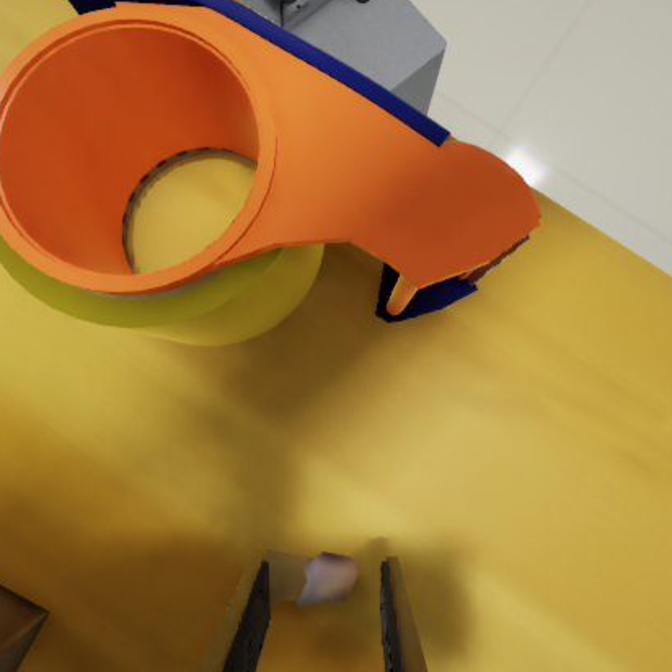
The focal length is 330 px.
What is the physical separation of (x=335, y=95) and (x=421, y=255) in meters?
0.050

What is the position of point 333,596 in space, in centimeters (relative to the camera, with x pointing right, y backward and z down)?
(0.0, -11.9, 10.0)

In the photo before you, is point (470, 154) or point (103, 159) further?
point (103, 159)

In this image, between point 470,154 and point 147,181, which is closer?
point 470,154

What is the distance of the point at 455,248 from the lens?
3.39 inches

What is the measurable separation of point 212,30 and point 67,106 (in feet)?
0.171

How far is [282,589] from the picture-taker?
0.121 metres

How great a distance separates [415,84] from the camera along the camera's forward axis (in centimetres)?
59.2

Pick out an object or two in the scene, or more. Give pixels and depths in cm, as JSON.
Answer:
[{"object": "small pinkish scrap", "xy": [322, 579], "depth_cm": 12.2}]

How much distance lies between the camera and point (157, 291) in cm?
9.0

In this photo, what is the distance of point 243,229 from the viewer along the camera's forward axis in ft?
0.291

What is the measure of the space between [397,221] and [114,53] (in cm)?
9.7

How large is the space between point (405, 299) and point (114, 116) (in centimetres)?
11.7

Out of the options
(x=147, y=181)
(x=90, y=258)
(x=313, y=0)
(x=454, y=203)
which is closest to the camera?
(x=454, y=203)

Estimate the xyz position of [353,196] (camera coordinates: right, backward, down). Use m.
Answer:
(0.005, -0.090, -0.036)

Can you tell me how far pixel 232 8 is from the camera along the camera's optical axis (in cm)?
9.8

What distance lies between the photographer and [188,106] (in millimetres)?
125

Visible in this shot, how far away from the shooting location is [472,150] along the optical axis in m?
0.089
